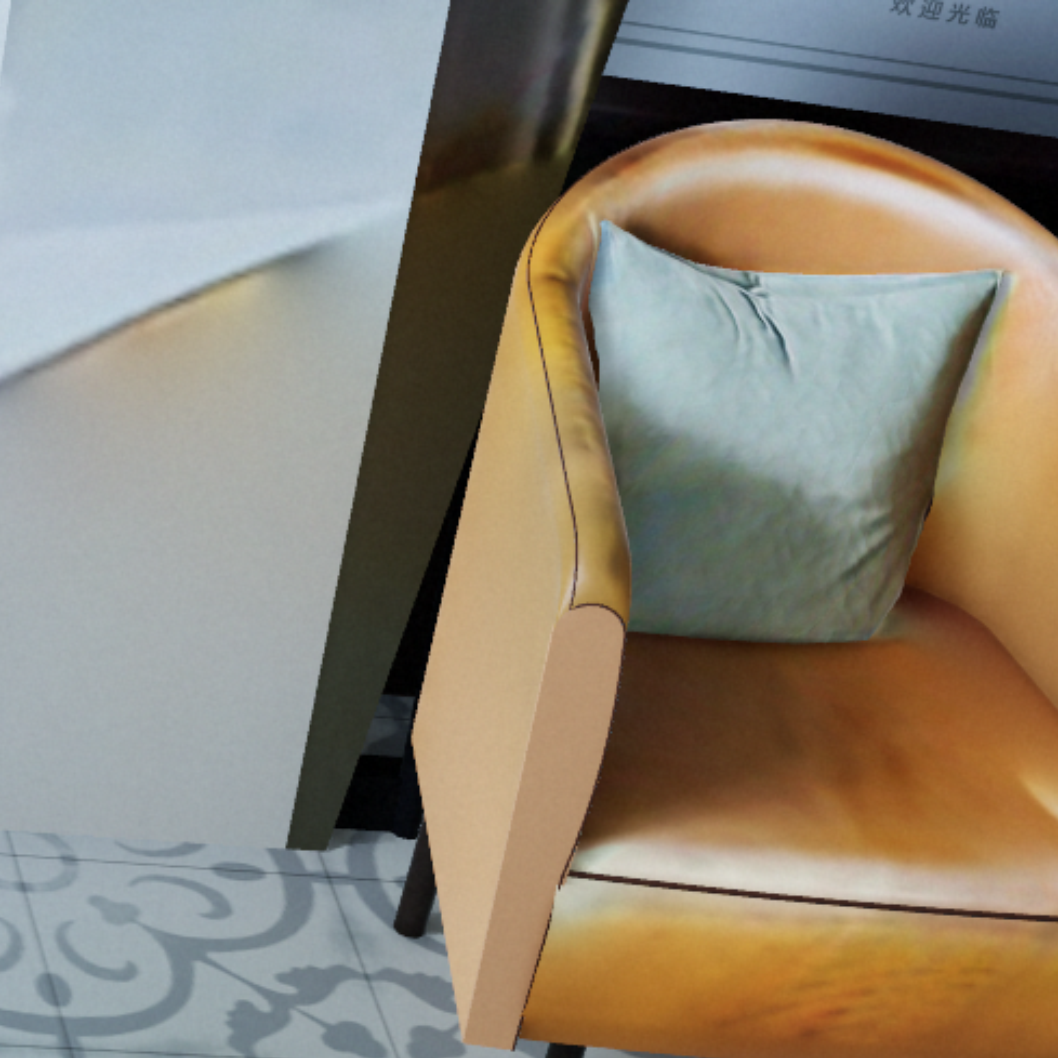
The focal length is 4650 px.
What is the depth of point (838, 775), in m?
3.85
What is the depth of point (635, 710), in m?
3.86
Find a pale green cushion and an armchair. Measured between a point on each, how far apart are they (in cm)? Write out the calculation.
Pale green cushion: pixel (779, 483), depth ≈ 400.0 cm
Armchair: pixel (898, 801), depth ≈ 384.3 cm
Gap in the image plane ≈ 28.7 cm
Depth gap = 400.0 - 384.3 = 15.7 cm
Total distance = √(gap in the image plane² + depth gap²) = √(28.7² + 15.7²) = 32.7 cm
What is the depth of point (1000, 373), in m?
4.14
